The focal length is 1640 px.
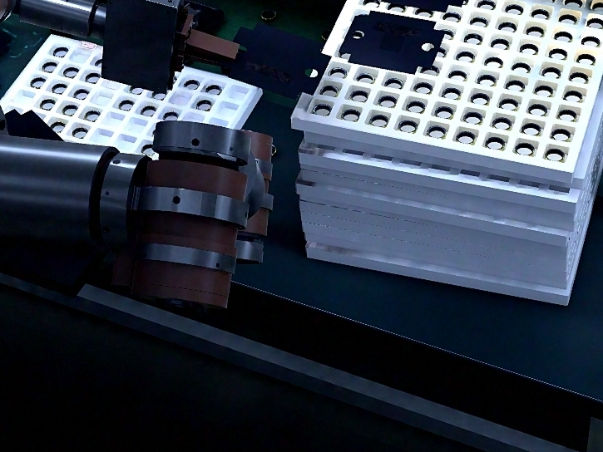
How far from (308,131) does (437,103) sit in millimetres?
157

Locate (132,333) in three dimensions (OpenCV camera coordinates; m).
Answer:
(-0.312, 0.199, 3.027)

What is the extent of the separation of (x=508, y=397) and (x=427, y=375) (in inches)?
5.96

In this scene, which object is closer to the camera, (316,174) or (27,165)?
(27,165)

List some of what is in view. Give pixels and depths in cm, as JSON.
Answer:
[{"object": "stacked trays", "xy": [558, 240], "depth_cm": 193.6}, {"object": "tray", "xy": [511, 110], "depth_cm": 195.0}, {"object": "black notched sheet", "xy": [275, 48], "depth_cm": 197.5}]

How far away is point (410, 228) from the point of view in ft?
6.625

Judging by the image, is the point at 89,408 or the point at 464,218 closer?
the point at 464,218

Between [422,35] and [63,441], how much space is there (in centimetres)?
117.6

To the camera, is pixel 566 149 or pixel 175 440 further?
pixel 175 440

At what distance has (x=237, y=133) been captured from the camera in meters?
1.402

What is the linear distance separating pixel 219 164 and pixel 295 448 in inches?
58.38

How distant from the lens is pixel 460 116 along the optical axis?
1936mm

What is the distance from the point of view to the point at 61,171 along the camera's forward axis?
4.611 ft

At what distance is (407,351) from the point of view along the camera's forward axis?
2.020 m

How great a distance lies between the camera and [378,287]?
2064 millimetres

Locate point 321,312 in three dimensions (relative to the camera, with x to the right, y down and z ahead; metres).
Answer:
(0.025, 0.109, 2.043)

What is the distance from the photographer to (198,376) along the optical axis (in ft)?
9.673

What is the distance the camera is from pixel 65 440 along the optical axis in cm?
286.8
